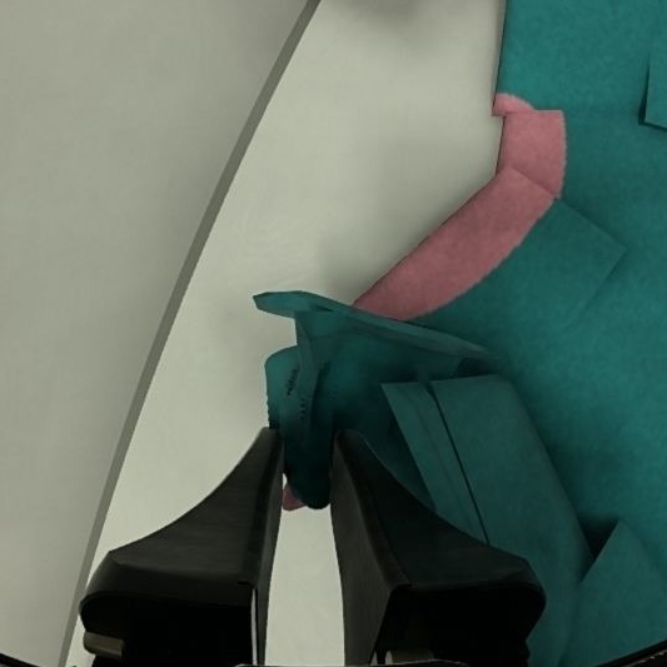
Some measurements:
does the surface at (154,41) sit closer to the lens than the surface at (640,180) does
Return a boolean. False
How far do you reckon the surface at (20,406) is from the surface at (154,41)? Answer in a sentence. As the crow flies, the surface at (20,406) to the surface at (154,41) is 0.207 m.
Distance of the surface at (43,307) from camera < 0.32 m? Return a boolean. True
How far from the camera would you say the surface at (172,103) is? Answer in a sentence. The surface at (172,103) lies at roughly 0.209 m from the camera.
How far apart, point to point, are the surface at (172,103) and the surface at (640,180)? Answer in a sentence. The segment joining the surface at (172,103) and the surface at (640,180) has a length of 0.219 m.
